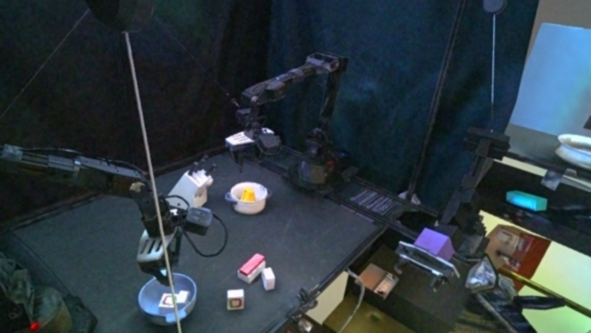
From the lens, the white rectangular block at (262,265) is about 0.95 m away.
The depth of the round container at (260,204) is 1.17 m.
The flat carton at (375,284) lies at roughly 1.29 m from the camera.
The depth of point (95,186) is 0.62 m.
Between point (265,145) and the teal box at (525,202), the one that comes first in depth is point (265,145).
